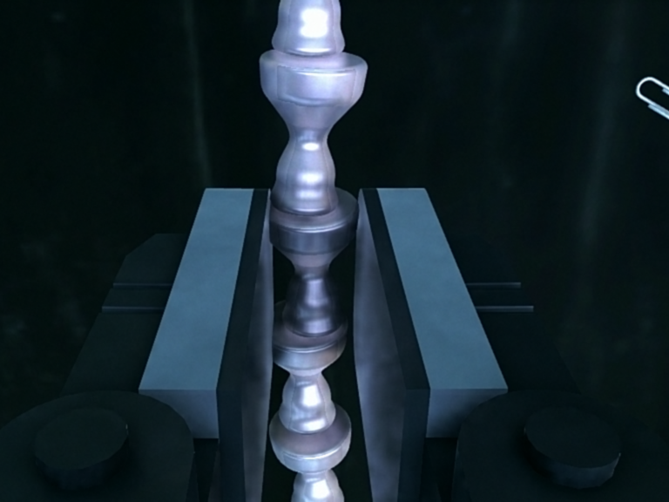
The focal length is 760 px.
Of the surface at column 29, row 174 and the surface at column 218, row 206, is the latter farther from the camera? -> no
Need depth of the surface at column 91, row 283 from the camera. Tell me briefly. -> Around 251 millimetres.
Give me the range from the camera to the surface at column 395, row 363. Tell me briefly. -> Roughly 54 millimetres from the viewpoint.
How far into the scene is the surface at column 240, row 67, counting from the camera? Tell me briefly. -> I'd estimate 220 millimetres.
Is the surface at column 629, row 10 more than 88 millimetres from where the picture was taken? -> yes
